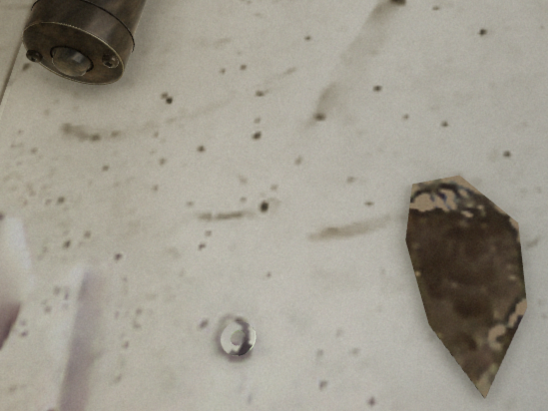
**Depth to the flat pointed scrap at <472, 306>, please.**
362 millimetres

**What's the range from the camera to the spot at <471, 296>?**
365 millimetres

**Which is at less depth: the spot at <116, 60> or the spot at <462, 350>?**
the spot at <462, 350>

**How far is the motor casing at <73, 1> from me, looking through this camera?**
431 millimetres

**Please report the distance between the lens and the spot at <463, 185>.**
390 millimetres

